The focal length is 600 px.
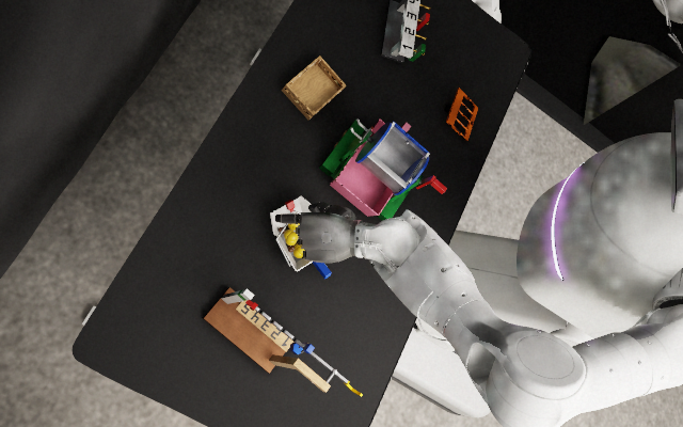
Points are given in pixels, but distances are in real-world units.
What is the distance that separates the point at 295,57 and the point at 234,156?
277 millimetres

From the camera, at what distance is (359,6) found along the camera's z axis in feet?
4.67

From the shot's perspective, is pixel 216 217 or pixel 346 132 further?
pixel 346 132

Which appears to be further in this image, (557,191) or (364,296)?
(364,296)

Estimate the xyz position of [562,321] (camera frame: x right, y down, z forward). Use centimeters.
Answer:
(50.5, 24.7, 136.1)

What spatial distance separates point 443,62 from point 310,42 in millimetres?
352

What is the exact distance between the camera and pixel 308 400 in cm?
121.2

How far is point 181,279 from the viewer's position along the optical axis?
115.9 centimetres

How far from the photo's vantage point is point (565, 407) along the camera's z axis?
742mm

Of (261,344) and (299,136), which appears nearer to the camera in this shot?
(261,344)

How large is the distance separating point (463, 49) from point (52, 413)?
152.0cm

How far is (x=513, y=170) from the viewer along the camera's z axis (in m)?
2.49

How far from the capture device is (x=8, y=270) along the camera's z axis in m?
1.73

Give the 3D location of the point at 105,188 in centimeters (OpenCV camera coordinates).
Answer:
(-74.0, -7.9, 186.8)

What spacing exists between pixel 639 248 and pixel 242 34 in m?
1.62

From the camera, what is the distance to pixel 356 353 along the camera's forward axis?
1268mm

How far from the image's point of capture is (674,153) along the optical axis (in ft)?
2.71

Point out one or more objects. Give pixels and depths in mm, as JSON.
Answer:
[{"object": "grating", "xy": [450, 117], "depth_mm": 1427}, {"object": "rotating drum", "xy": [396, 154], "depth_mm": 1287}, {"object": "numbered rack", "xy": [398, 17], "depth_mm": 1451}, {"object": "wooden stand", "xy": [238, 305], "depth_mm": 1172}, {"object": "crate", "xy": [315, 89], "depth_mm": 1335}]
